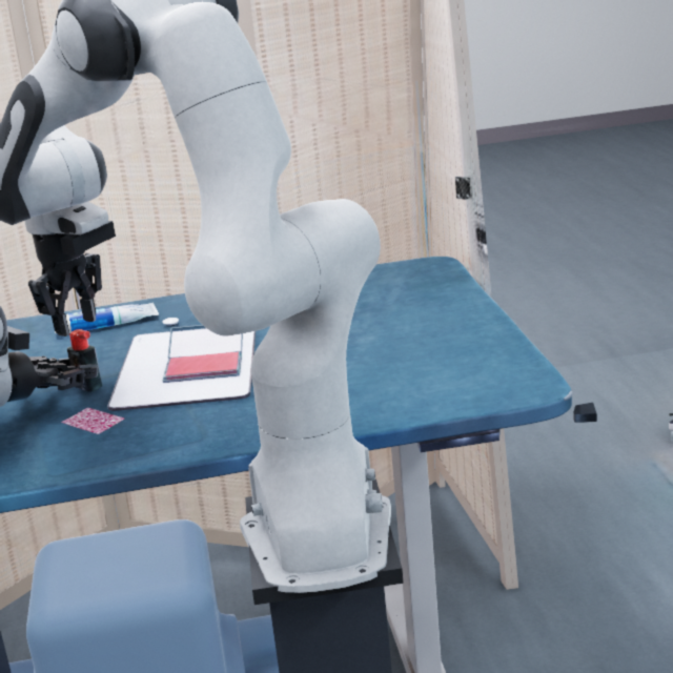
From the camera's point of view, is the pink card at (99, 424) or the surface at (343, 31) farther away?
the surface at (343, 31)
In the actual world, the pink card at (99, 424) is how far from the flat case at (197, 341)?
0.9 feet
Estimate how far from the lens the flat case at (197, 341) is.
6.4 feet
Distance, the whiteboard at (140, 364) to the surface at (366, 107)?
2.8 feet
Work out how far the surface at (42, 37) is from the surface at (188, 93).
4.1 feet
